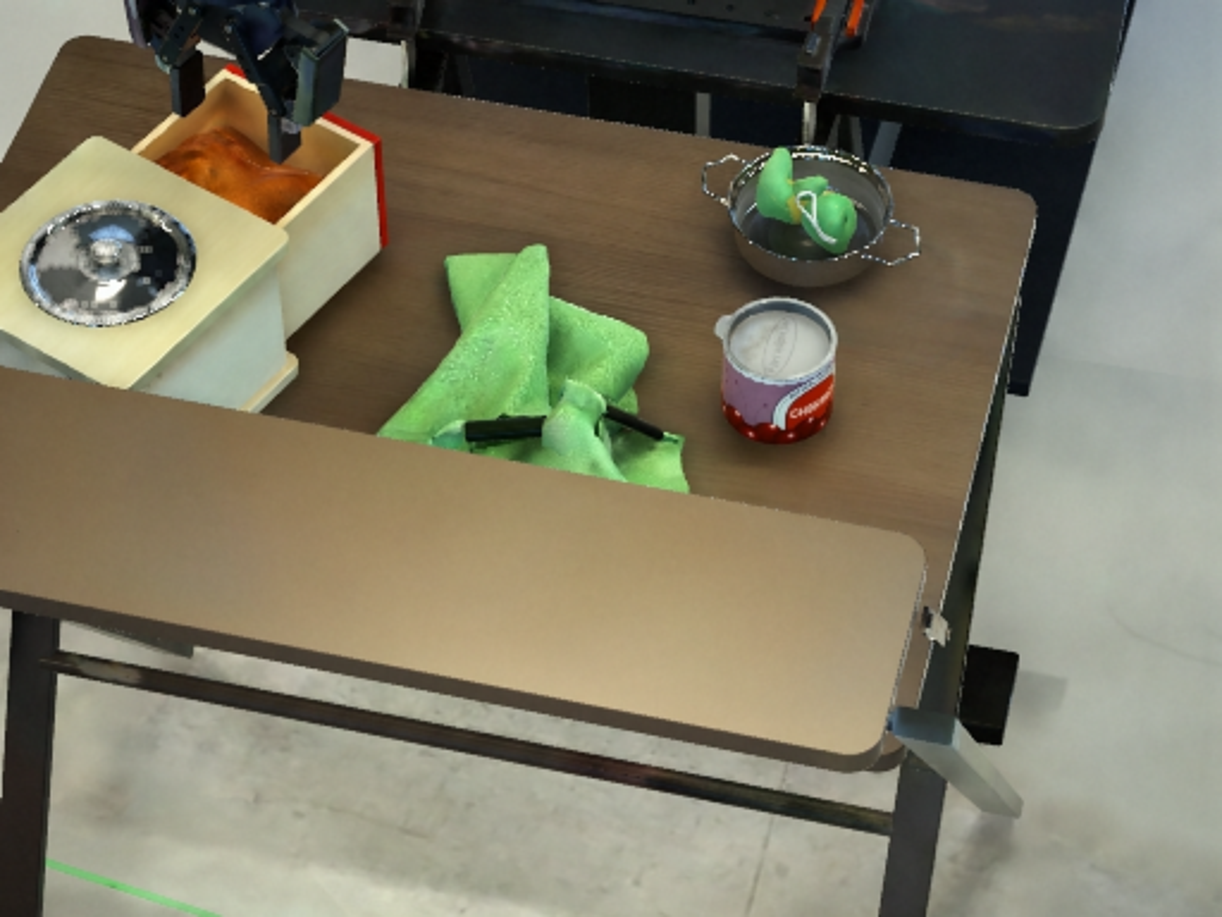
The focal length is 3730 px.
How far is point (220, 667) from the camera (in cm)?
295.5
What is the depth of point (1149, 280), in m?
3.23
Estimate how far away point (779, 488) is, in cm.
212.6
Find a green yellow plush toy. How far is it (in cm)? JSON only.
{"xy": [822, 213], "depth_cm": 221.8}
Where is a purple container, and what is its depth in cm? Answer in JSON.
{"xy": [784, 416], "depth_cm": 213.0}
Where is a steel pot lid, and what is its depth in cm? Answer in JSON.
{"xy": [96, 239], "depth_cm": 210.1}
